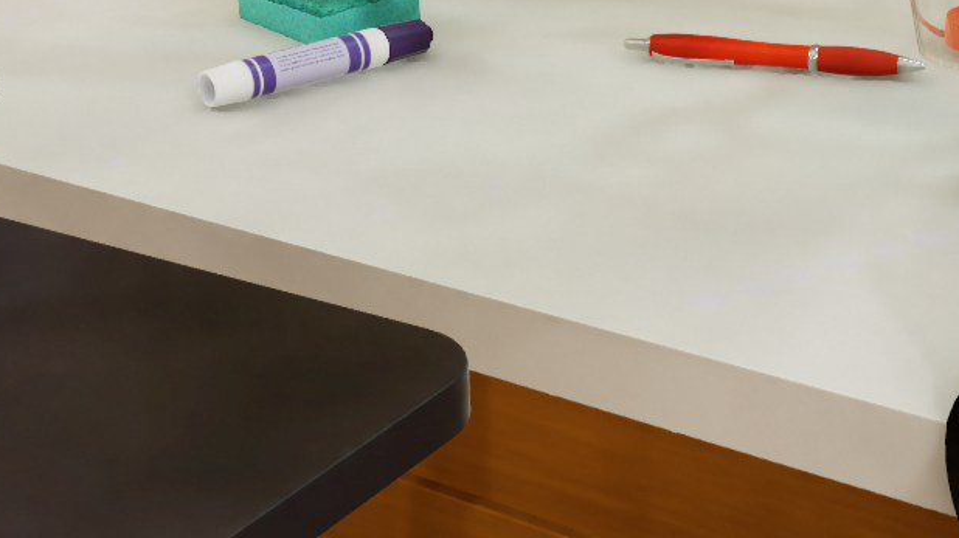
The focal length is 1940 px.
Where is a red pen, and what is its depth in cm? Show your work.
Pixel: (753, 55)
Edge pixels: (623, 44), (926, 67)
Size in pixels = √((926 − 623)² + (67 − 44)²) = 304 px
Real size ≈ 13.7 cm
Distance = focal length × real size / size in pixels = 1940 × 13.7 / 304 = 87.4 cm
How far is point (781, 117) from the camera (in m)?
0.813
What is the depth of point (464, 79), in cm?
87.5
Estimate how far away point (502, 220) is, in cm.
71.2
